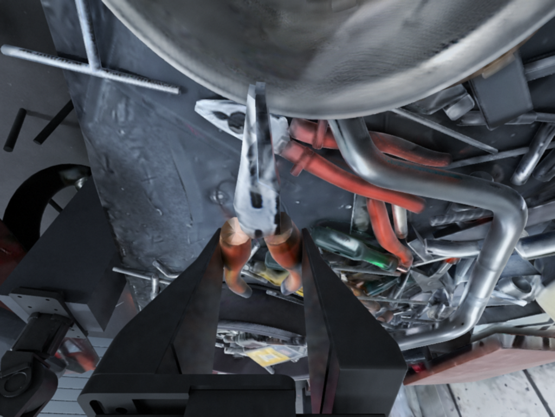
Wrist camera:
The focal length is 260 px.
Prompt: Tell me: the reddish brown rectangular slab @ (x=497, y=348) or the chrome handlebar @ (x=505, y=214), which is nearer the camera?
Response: The chrome handlebar is the nearer one.

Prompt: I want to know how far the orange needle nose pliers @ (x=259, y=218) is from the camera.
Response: It's about 11.6cm away.

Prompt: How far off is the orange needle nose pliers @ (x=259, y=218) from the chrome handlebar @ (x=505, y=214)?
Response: roughly 21.3cm

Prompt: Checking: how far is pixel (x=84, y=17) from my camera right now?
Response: 15.3cm from the camera.

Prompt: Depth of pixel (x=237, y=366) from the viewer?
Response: Pixel (x=237, y=366) sits about 48.4cm away.

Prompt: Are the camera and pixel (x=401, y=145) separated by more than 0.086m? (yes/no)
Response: Yes

